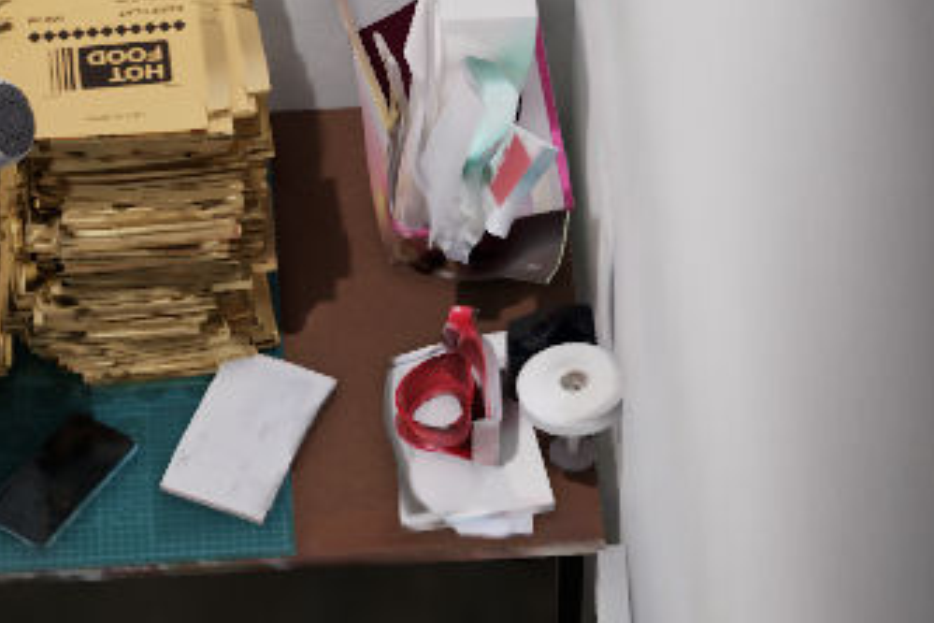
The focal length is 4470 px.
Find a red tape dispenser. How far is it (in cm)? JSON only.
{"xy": [475, 352], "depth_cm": 450.2}
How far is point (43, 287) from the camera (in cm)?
447.4
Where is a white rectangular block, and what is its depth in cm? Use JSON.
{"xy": [461, 108], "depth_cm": 447.8}
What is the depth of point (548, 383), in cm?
441.6
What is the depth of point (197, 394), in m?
4.55
